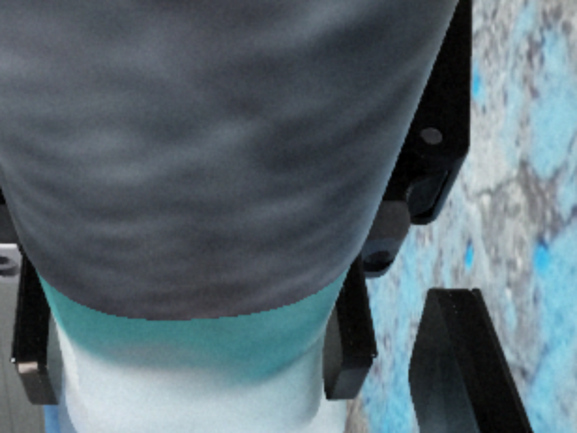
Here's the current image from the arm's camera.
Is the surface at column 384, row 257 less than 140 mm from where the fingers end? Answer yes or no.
yes
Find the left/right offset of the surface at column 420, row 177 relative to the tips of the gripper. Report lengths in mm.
From here, 58 mm to the right.
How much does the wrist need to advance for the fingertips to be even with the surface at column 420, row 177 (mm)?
45 mm or so.
